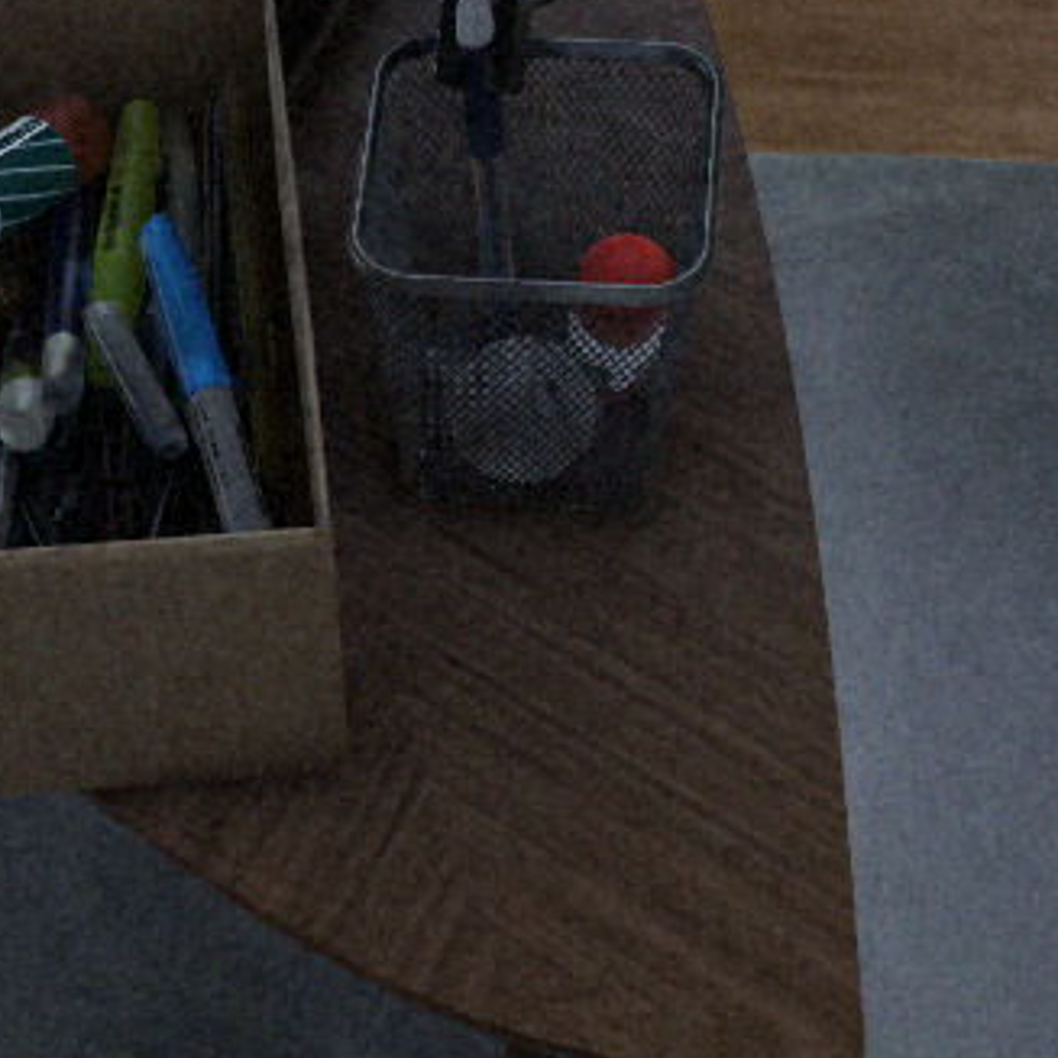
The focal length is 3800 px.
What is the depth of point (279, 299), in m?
1.17
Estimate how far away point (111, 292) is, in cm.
110.1
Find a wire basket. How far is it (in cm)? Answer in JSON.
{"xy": [441, 464], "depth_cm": 109.5}
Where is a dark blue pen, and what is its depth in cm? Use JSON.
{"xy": [477, 24], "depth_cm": 104.2}
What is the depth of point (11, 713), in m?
1.03
